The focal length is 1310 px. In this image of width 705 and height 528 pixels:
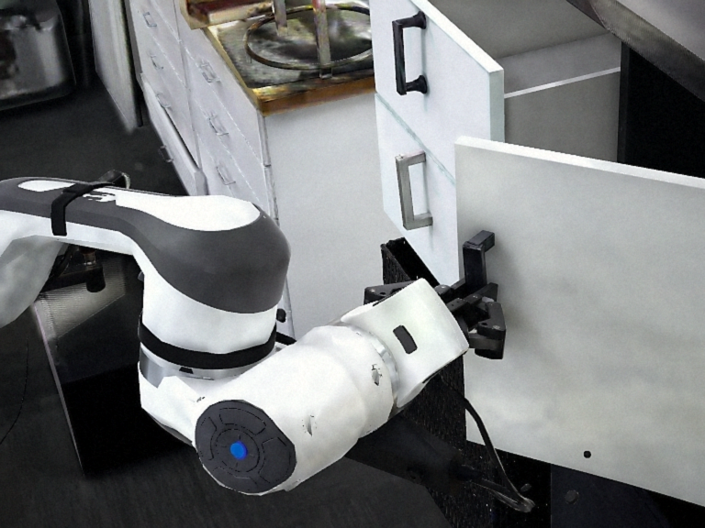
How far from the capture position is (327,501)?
3.008 meters

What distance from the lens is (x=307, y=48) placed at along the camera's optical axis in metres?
3.031

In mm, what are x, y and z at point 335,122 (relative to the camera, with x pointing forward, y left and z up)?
(2954, 38, 320)

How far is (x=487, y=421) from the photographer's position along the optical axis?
4.111 ft

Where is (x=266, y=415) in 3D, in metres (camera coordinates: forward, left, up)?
(0.854, 0.056, -0.099)

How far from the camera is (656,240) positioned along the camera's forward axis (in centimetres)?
104.9

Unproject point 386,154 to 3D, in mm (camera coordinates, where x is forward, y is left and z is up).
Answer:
(1568, -41, 132)

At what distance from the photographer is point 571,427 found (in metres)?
1.205

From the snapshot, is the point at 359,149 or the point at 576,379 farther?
the point at 359,149

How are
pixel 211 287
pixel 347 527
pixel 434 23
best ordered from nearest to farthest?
pixel 211 287 → pixel 434 23 → pixel 347 527

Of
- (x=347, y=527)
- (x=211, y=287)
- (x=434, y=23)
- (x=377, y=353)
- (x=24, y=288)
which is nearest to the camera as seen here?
(x=211, y=287)

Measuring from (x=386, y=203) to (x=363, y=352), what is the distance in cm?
70.1

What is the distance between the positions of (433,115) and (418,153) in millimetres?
64

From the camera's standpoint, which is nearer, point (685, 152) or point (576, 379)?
point (576, 379)

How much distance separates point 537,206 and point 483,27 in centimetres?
50.0

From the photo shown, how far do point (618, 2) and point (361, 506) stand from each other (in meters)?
1.965

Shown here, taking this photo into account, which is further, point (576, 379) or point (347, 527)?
point (347, 527)

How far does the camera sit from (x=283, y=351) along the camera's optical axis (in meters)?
0.917

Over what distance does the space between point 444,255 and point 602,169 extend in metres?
0.432

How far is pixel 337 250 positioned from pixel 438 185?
1.728 metres

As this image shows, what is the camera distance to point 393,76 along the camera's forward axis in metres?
1.474

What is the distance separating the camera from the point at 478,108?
124.6 cm

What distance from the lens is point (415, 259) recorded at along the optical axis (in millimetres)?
1684
